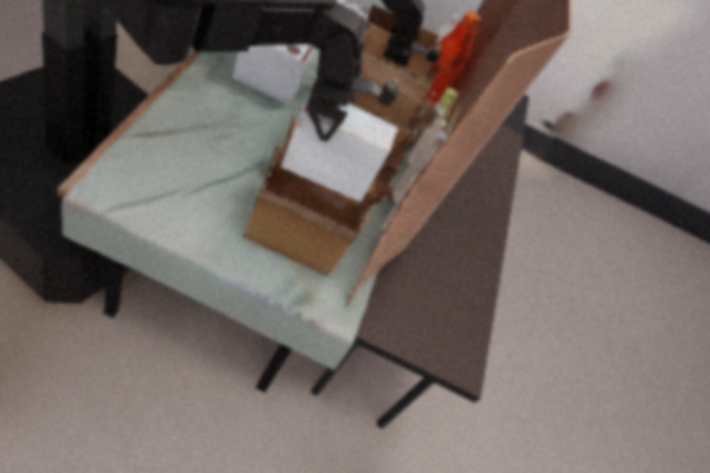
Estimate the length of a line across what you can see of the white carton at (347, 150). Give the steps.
Actual size ~ 16.5 cm
Endpoints: (295, 127), (381, 165)
Apparent size = sqrt((381 - 295)**2 + (165 - 127)**2) = 94 px
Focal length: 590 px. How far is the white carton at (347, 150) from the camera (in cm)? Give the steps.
Distance = focal length * actual size / apparent size = 590 * 16.5 / 94 = 103.6 cm
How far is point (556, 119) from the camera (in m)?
2.605
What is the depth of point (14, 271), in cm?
157.0
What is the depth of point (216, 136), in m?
1.436
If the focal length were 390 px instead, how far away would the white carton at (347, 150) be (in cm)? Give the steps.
Distance = focal length * actual size / apparent size = 390 * 16.5 / 94 = 68.5 cm
